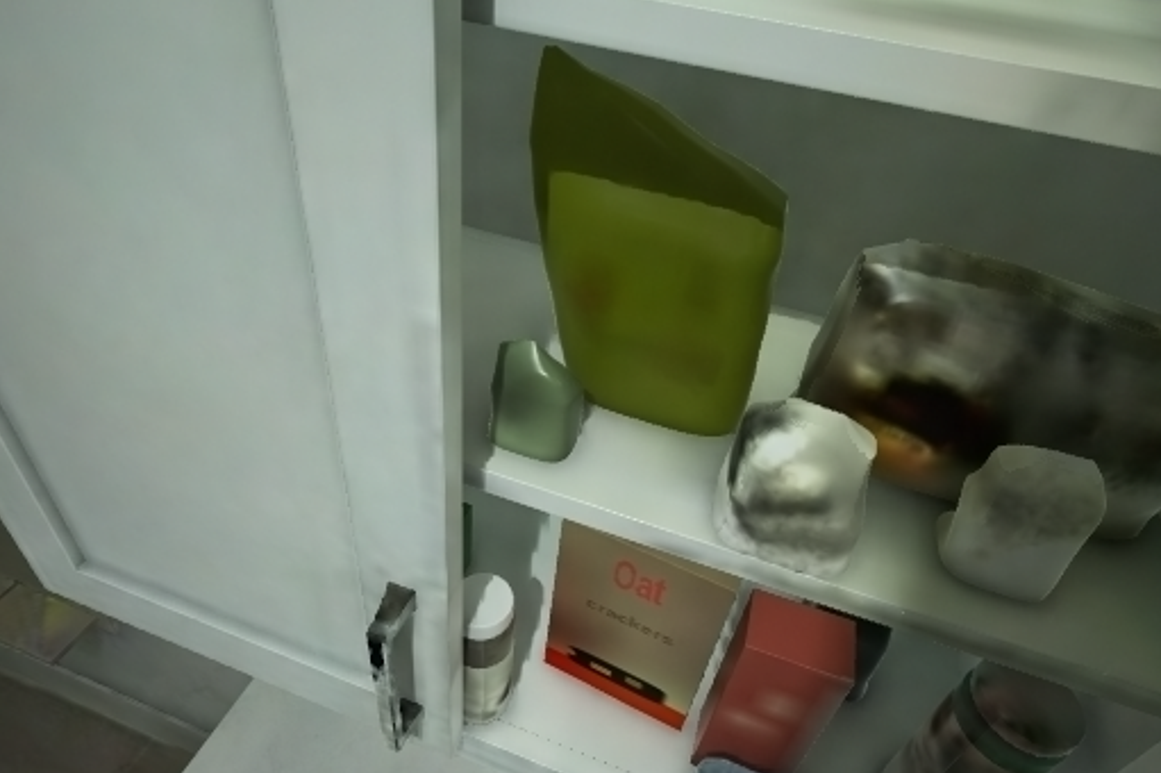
The physical width of the small rounded block at [550, 433] comes out to 51 millimetres.
The distance between the camera and the cylindrical container at [971, 746] comes out to 424 millimetres.
